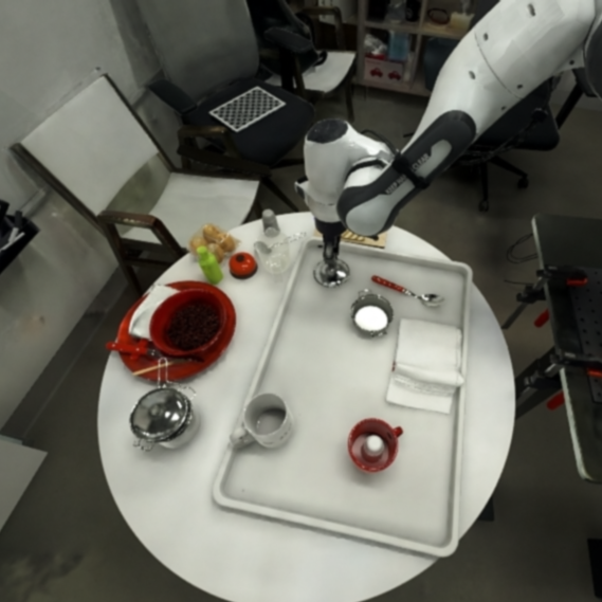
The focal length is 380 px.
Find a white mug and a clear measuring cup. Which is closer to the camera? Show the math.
White mug: at (261, 415), depth ≈ 77.1 cm
Clear measuring cup: at (272, 254), depth ≈ 99.6 cm
Compare the depths: 77.1 < 99.6
Closer: white mug
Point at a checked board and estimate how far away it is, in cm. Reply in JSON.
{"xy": [254, 99], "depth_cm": 171.9}
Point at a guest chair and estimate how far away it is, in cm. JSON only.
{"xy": [112, 130], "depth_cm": 140.9}
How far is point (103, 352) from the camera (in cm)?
162.1
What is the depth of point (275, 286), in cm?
95.2
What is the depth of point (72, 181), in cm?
129.0
